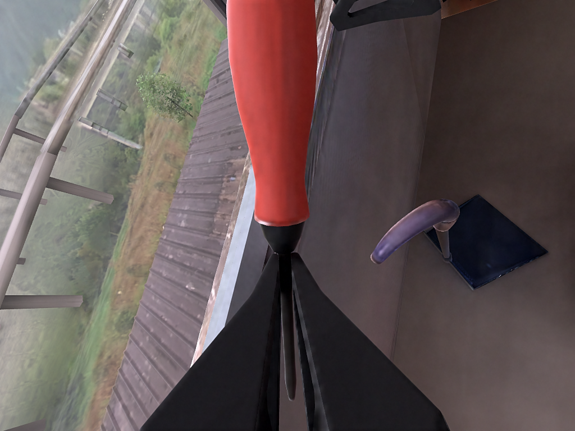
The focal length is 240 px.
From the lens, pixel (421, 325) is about 86.8 centimeters away.
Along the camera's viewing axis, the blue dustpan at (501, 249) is 80.0 centimeters out.
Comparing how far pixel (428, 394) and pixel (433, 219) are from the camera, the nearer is pixel (433, 219).
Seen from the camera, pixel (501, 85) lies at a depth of 92.8 centimeters.
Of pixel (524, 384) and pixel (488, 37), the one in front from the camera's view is pixel (524, 384).
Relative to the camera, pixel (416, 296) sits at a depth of 89.9 centimeters.
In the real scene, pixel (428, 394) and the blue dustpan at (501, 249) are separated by 54.3 centimeters, point to point.
